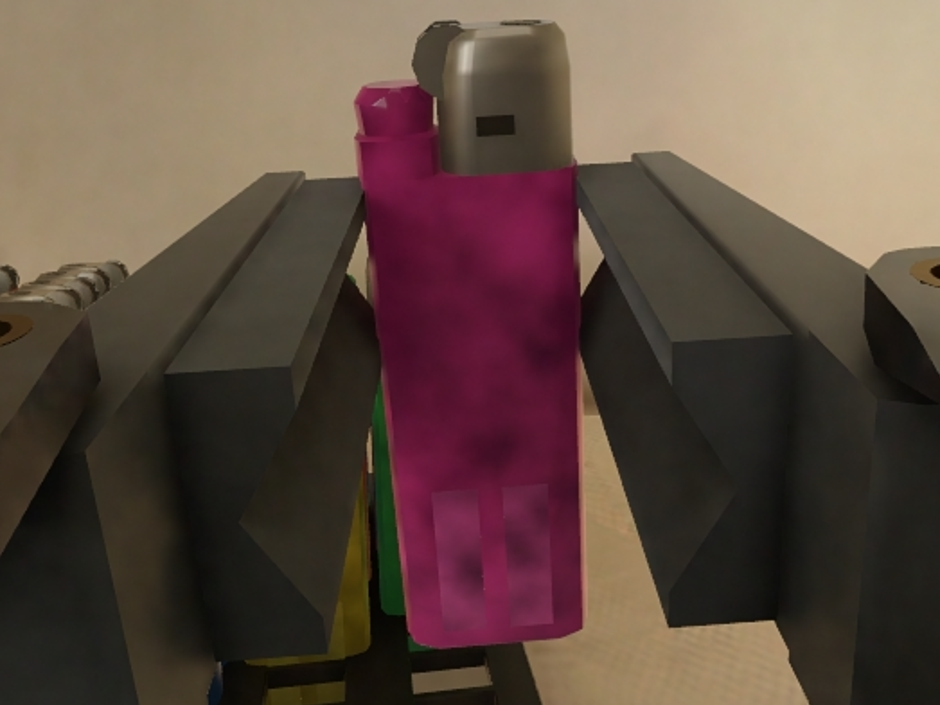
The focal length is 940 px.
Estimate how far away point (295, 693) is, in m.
0.176
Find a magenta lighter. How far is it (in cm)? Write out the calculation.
Location: (514, 339)
Endpoints: (379, 338), (580, 324)
Apparent size = √((580 - 379)² + (338 - 324)²) = 201 px
Physical size ≈ 2.3 cm
Depth = focal length · physical size / apparent size = 940 · 2.3 / 201 = 10.8 cm
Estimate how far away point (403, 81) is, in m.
0.102
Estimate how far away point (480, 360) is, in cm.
10.7
